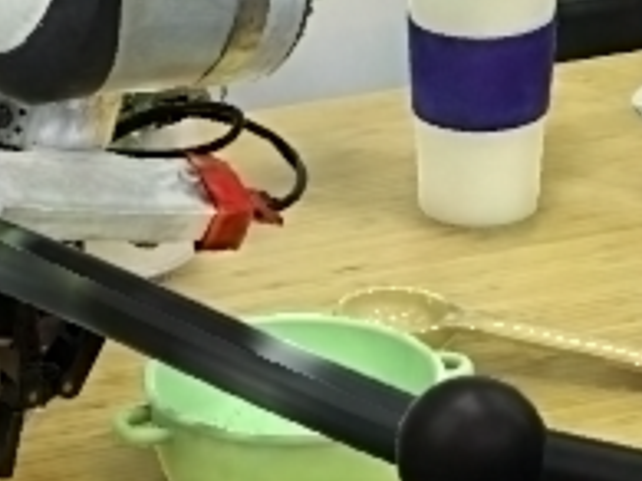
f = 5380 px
[request] What's the camera depth reading for the white cup at (x=508, y=54), in metres?
[reply] It's 3.03 metres away.
[request] Less than 1.9 metres between the lens and the beige spoon at (x=436, y=314)? Reply YES or NO.
[reply] NO
[request] delta depth the point at (x=383, y=192) vs the point at (x=265, y=41), in metres?
[reply] The point at (x=383, y=192) is 0.68 metres farther back.
[request] Give me the depth of the point at (x=107, y=423). (in metres)
[reply] Its depth is about 2.84 metres.
[request] From where this photo was taken, how far away is the point at (x=482, y=479), in metres?
[reply] 1.77 metres.
[request] Tell me the distance between the point at (x=278, y=360) and the beige spoon at (x=436, y=314). (in metres)
[reply] It's about 1.09 metres.
